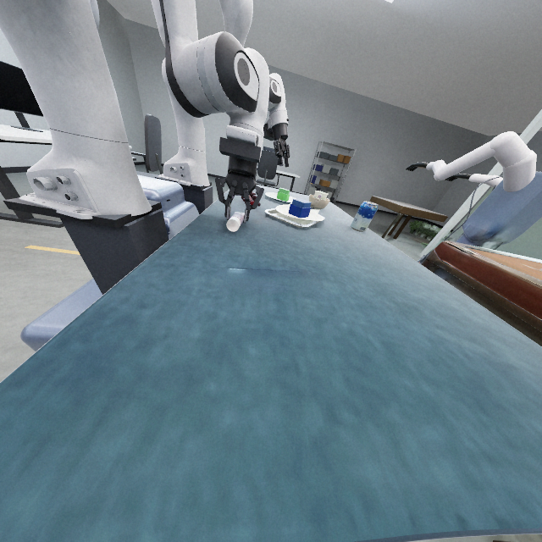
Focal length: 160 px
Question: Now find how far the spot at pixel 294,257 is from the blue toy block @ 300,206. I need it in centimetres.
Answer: 33.5 cm

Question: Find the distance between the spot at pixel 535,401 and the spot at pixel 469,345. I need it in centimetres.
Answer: 7.3 cm

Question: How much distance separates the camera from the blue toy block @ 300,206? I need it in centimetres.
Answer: 63.2 cm

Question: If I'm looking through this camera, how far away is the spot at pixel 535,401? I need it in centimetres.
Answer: 20.0 cm

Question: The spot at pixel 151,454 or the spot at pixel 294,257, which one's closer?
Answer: the spot at pixel 151,454

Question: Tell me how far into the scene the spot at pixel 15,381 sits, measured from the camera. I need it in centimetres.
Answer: 12.7 cm

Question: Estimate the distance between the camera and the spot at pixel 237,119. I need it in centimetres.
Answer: 36.7 cm

